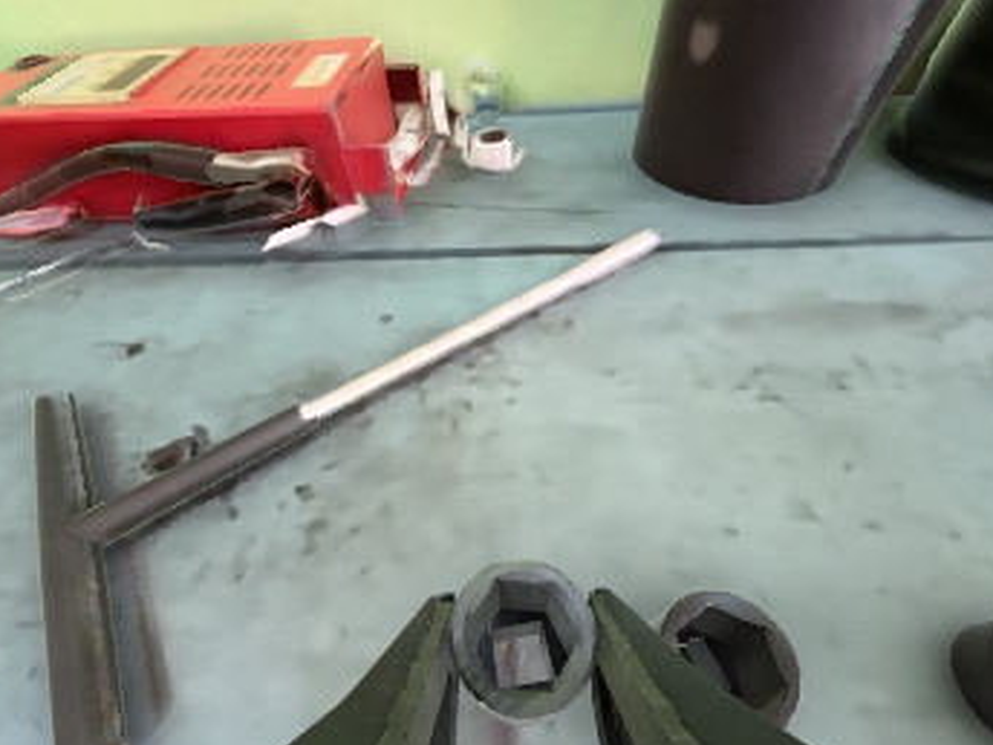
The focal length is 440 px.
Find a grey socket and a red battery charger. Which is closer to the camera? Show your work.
Grey socket: at (523, 613), depth ≈ 9.8 cm
Red battery charger: at (333, 114), depth ≈ 22.4 cm
Compare the depths: 9.8 < 22.4
Answer: grey socket
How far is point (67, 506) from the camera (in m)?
0.155
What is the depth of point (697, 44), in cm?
21.3
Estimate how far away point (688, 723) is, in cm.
4.8
